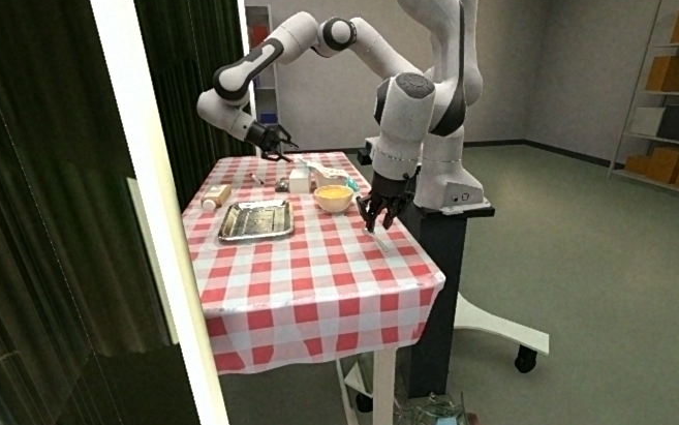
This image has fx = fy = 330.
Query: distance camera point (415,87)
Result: 0.538 m
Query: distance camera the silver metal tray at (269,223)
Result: 0.920 m
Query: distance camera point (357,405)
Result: 1.152 m
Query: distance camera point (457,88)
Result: 0.628 m
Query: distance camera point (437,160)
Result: 0.895 m
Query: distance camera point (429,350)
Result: 1.124 m
